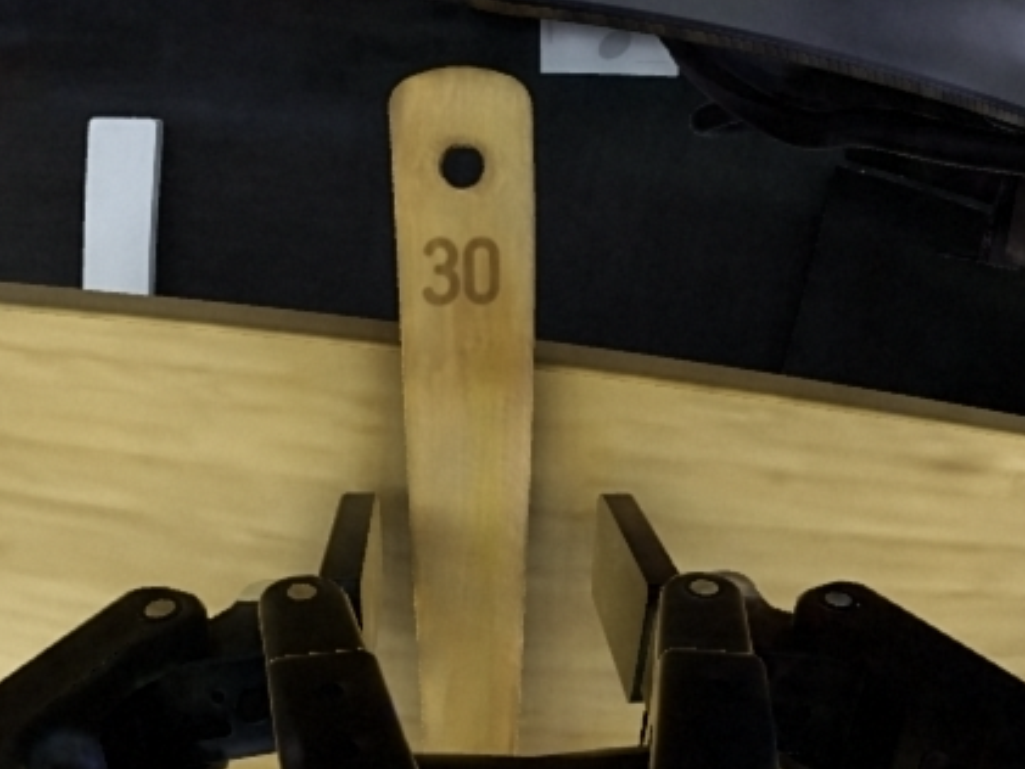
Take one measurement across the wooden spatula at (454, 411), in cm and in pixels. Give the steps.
Real size ≈ 2.2 cm
Opposite edges: (404, 413), (533, 410)
Apparent size = √((533 - 404)² + (413 - 410)²) = 129 px
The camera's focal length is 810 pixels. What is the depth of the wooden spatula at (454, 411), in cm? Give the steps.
Distance = focal length × real size / apparent size = 810 × 2.2 / 129 = 13.8 cm
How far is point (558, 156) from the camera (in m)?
0.804
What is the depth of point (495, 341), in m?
0.137
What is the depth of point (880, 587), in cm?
17.0
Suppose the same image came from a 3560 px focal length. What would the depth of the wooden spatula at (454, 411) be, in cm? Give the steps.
Distance = focal length × real size / apparent size = 3560 × 2.2 / 129 = 60.7 cm
